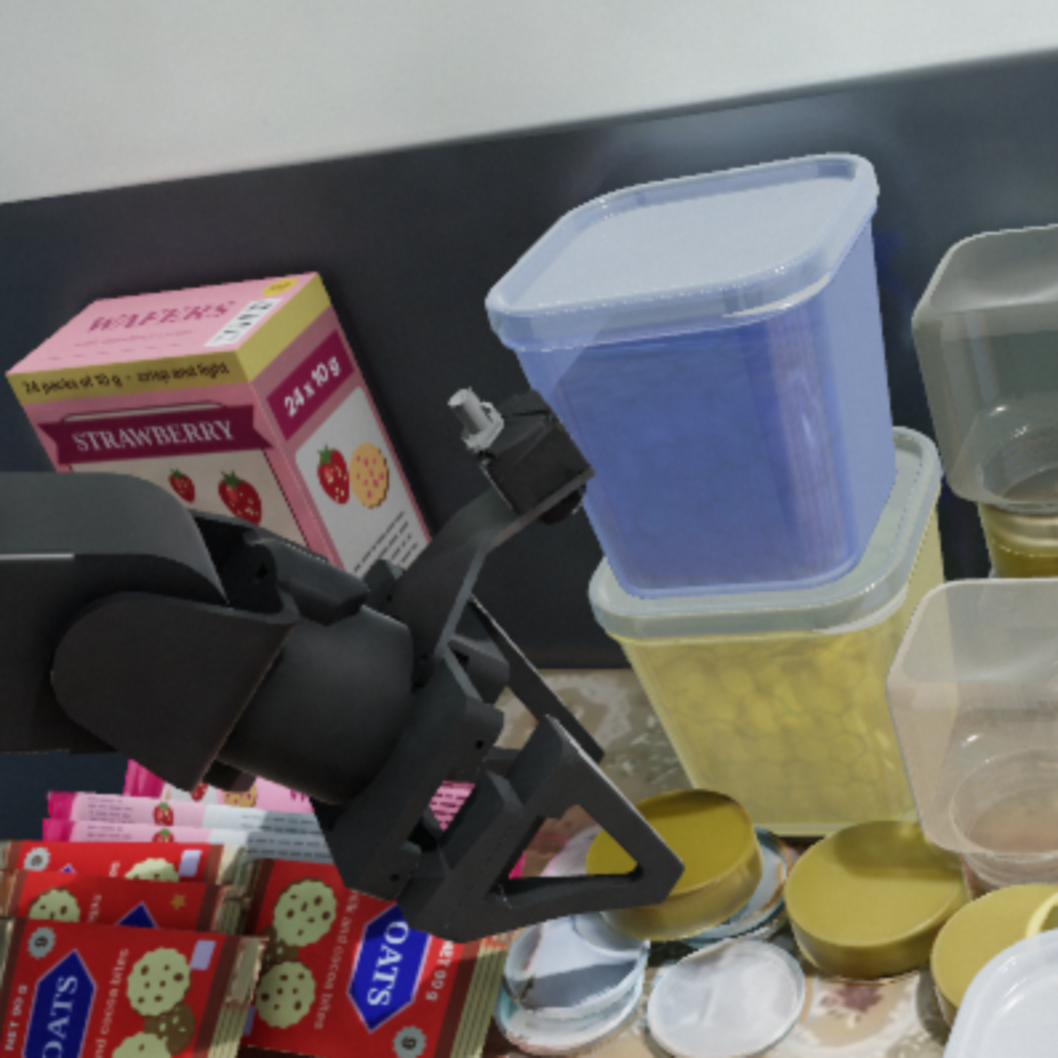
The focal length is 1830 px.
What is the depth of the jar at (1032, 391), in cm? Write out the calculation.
Actual span ≈ 8.7 cm
Endpoints: (1028, 229), (1036, 514)
Apparent span = √((1036 − 1028)² + (514 − 229)²) = 285 px
Depth = focal length × actual span ÷ apparent span = 1830 × 8.7 ÷ 285 = 55.9 cm
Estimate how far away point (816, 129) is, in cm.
57.4
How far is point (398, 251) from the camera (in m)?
0.66
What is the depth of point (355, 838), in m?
0.51
